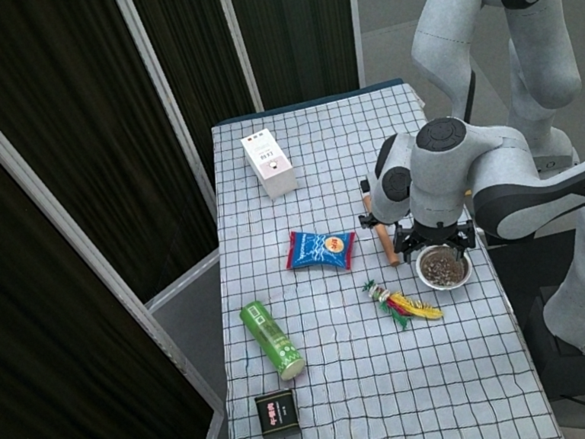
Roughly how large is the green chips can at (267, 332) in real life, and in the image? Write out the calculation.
True span: about 20.2 cm
Opposite edges: (249, 306), (297, 374)
Span in pixels = sqrt((297 - 249)^2 + (374 - 306)^2) = 83 px
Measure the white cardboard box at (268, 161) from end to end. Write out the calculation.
True span: about 22.1 cm
Opposite edges: (252, 134), (287, 192)
Span in pixels = sqrt((287 - 252)^2 + (192 - 134)^2) = 68 px
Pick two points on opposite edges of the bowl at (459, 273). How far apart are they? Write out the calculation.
True span: about 13.4 cm
Opposite edges: (417, 256), (469, 278)
Span in pixels = sqrt((469 - 417)^2 + (278 - 256)^2) = 56 px
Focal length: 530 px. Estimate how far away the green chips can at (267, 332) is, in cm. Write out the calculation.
Depth = focal length * true span / span in pixels = 530 * 20.2 / 83 = 129.0 cm
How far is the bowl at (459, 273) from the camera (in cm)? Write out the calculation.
Depth = focal length * true span / span in pixels = 530 * 13.4 / 56 = 126.8 cm
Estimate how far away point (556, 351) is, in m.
1.186
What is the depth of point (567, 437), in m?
1.637
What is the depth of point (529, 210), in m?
0.710
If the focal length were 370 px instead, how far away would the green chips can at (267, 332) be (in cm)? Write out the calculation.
Depth = focal length * true span / span in pixels = 370 * 20.2 / 83 = 90.0 cm
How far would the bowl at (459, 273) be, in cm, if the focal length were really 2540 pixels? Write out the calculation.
Depth = focal length * true span / span in pixels = 2540 * 13.4 / 56 = 607.8 cm
